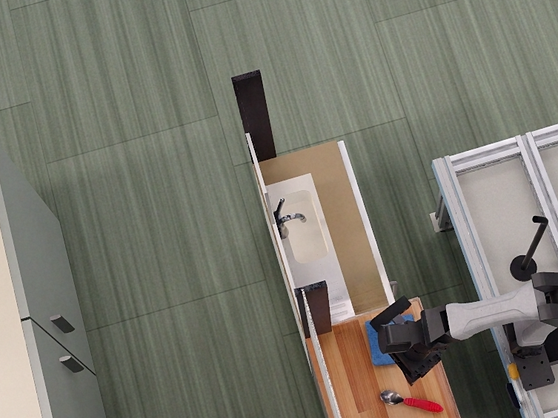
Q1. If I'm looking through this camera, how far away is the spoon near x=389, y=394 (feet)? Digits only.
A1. 8.6

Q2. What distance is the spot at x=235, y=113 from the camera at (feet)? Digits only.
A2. 11.2

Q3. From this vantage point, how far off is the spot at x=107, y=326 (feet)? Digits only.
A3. 10.7

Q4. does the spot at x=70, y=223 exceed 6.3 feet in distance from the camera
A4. yes

